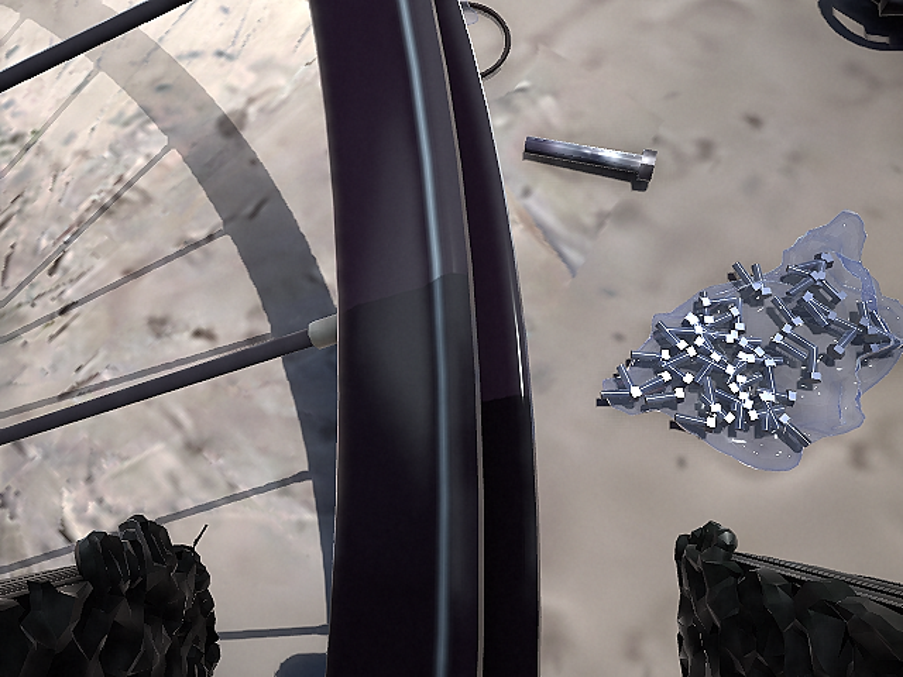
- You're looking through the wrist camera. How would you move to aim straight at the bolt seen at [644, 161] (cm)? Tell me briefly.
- Approximately 6.7 cm to the right and 4.8 cm up.
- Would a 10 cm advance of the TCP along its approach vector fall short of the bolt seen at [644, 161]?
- Yep
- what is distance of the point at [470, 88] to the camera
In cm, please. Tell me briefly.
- 9.3 cm.
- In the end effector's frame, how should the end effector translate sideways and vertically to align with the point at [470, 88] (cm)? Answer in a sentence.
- Aligning the claw with the point at [470, 88] in gripper coordinates takes 0.4 cm to the right and 5.2 cm up.
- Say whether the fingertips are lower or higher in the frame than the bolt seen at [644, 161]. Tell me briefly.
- In the frame, the fingertips appear lower than the bolt seen at [644, 161].
